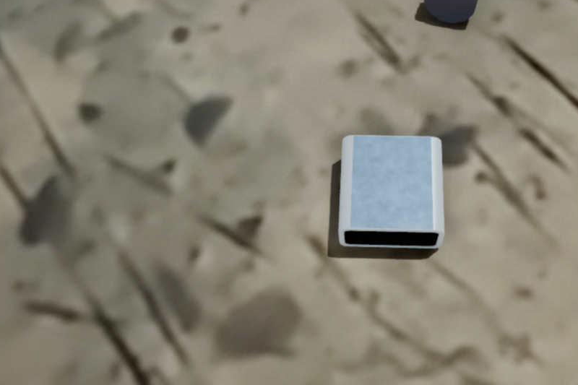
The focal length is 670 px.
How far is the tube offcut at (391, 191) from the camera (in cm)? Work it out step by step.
Real size ~ 3.3 cm
Edges: (390, 247), (393, 135)
Size in pixels = sqrt((393 - 390)**2 + (247 - 135)**2) = 112 px
Depth = focal length * real size / size in pixels = 670 * 3.3 / 112 = 19.7 cm
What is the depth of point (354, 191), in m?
0.188
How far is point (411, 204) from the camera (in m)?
0.186
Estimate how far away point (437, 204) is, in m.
0.186
